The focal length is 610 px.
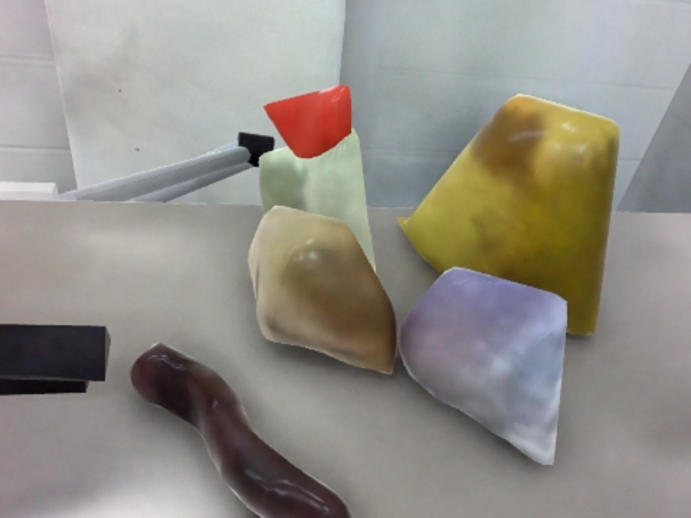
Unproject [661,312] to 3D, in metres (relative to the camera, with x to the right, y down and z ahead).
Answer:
(0.131, 0.022, 0.248)

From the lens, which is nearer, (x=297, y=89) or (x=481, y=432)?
(x=481, y=432)

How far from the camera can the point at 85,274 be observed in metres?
0.222

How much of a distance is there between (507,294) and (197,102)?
1109 millimetres

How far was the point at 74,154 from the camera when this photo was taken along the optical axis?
1.216 metres

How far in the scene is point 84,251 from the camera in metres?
0.231

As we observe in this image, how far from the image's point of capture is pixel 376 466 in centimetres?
17.6

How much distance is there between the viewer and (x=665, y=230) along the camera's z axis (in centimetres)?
29.8

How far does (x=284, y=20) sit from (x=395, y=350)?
1.025 m

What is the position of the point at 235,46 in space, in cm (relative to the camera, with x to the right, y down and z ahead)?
(-20.2, -39.0, 111.8)

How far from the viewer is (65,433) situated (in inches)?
6.78

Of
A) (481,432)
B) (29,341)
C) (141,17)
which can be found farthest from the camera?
(141,17)

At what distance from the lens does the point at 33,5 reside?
116.7 centimetres

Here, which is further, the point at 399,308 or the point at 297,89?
the point at 297,89

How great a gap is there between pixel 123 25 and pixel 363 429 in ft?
3.502

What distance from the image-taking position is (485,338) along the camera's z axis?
17.3cm

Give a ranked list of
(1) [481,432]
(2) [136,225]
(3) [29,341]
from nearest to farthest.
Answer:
(3) [29,341] < (1) [481,432] < (2) [136,225]

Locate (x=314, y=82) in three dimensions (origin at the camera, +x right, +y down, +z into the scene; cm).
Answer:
(-6.0, -34.5, 118.6)

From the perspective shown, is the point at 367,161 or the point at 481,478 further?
the point at 367,161

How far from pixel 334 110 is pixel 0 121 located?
1349 mm

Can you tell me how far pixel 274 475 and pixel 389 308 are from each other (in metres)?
0.062

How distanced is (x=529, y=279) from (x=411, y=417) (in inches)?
2.63

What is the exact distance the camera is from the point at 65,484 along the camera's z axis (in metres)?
0.161
